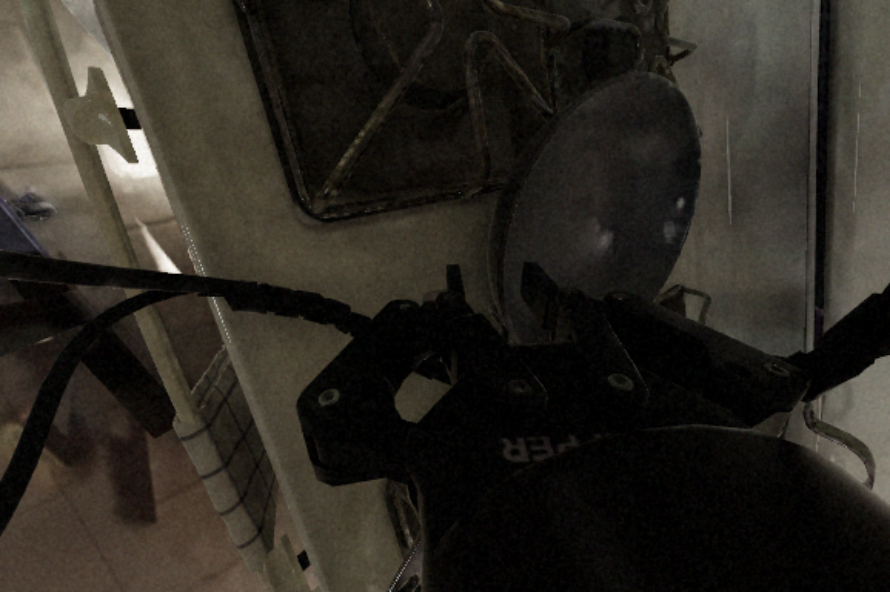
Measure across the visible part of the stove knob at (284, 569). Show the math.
Actual span ≈ 3.3 cm
Opposite edges: (263, 572), (306, 568)
Apparent span = √((306 − 263)² + (572 − 568)²) = 43 px
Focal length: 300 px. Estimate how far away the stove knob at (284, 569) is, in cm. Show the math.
Distance from the camera = focal length × actual span / apparent span = 300 × 3.3 / 43 = 23.0 cm
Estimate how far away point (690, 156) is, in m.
0.231
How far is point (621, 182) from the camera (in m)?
0.258
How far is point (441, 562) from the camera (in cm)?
4.3
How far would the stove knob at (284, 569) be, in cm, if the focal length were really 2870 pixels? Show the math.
Distance from the camera = focal length × actual span / apparent span = 2870 × 3.3 / 43 = 220.3 cm
